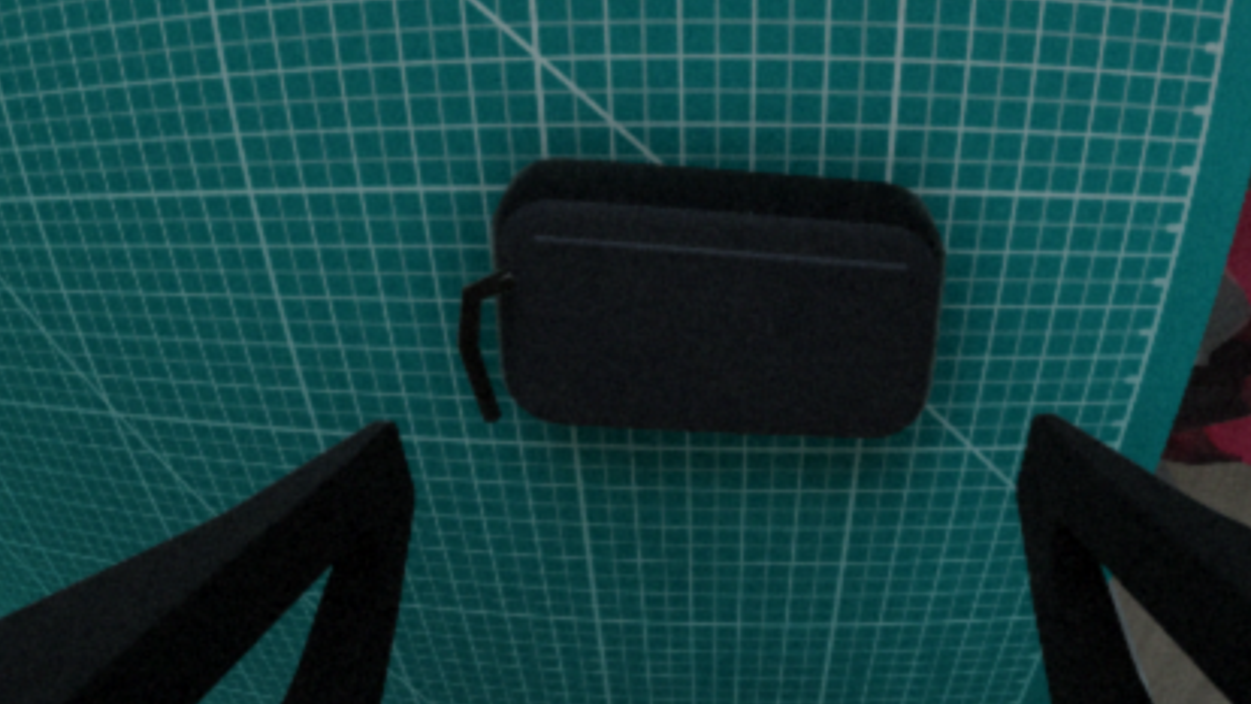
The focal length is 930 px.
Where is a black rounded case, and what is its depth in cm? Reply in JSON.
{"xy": [672, 309], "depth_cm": 13.0}
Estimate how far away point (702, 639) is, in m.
0.191
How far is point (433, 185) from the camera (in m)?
0.138
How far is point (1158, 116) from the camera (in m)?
0.126
